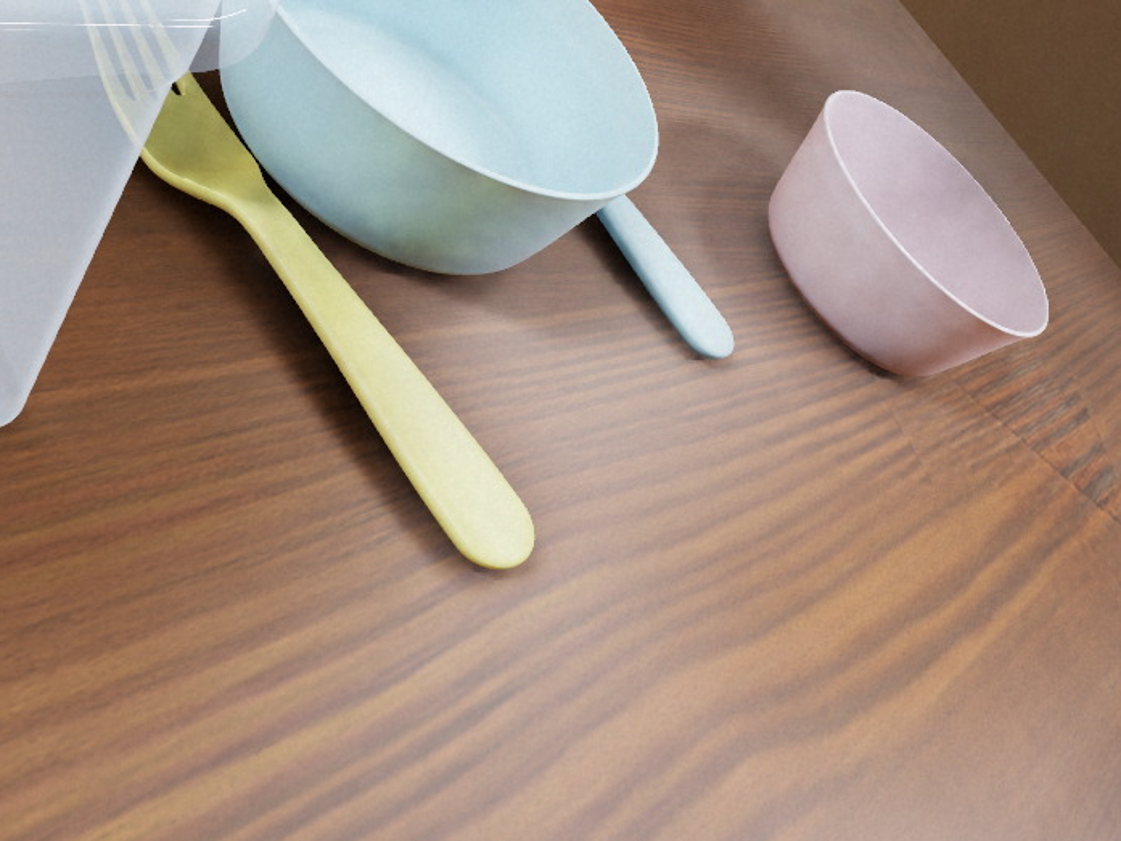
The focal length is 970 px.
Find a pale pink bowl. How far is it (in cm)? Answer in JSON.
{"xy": [944, 261], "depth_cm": 42.0}
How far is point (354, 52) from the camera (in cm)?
28.4
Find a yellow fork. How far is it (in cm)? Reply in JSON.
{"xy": [447, 491], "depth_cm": 20.9}
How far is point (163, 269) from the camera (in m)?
0.209
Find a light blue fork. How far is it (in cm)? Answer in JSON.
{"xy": [714, 340], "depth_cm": 30.5}
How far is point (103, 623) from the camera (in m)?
0.163
